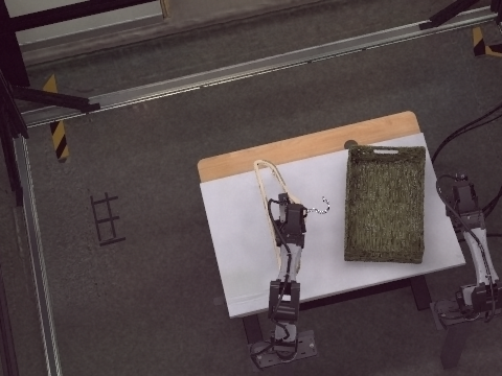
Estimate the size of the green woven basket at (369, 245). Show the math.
Physical span ≈ 40.2 cm
Edge pixels: (383, 261), (386, 146)
Span in pixels = √((386 - 383)² + (261 - 146)²) = 115 px
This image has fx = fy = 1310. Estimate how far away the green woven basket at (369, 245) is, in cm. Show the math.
Depth = focal length × physical span / span in pixels = 1310 × 40.2 / 115 = 457.9 cm
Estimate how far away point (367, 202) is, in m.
4.490
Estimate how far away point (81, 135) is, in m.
5.370
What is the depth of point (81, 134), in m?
5.372
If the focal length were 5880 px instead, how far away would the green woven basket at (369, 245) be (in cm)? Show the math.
Depth = focal length × physical span / span in pixels = 5880 × 40.2 / 115 = 2055.4 cm
